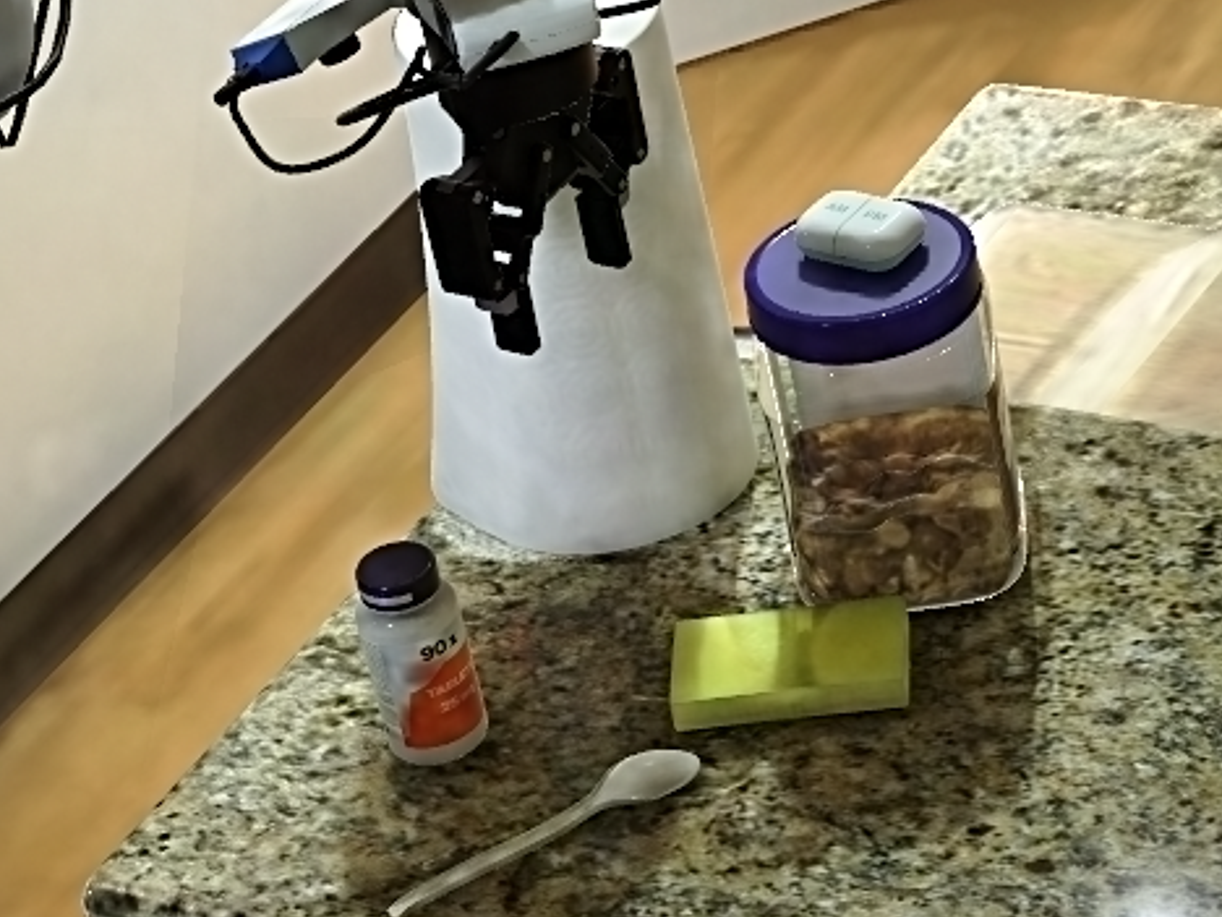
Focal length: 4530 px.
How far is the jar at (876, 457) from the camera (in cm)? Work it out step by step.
True size: about 11.6 cm
Opposite edges: (778, 477), (1012, 430)
Apparent size = sqrt((1012 - 778)^2 + (477 - 430)^2) = 239 px
Depth = focal length * true size / apparent size = 4530 * 11.6 / 239 = 219.9 cm
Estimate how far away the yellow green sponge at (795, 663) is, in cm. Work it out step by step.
True size: about 11.5 cm
Opposite edges: (671, 677), (908, 651)
Apparent size = sqrt((908 - 671)^2 + (677 - 651)^2) = 238 px
Depth = focal length * true size / apparent size = 4530 * 11.5 / 238 = 218.9 cm
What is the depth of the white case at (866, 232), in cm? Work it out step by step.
True size: about 6.0 cm
Opposite edges: (799, 218), (918, 243)
Apparent size = sqrt((918 - 799)^2 + (243 - 218)^2) = 122 px
Depth = focal length * true size / apparent size = 4530 * 6.0 / 122 = 222.8 cm
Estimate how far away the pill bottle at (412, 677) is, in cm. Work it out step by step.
True size: about 4.9 cm
Opposite edges: (373, 687), (472, 663)
Apparent size = sqrt((472 - 373)^2 + (687 - 663)^2) = 102 px
Depth = focal length * true size / apparent size = 4530 * 4.9 / 102 = 217.6 cm
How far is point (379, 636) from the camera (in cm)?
216.2
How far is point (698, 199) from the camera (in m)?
2.270
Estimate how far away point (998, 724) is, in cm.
214.1
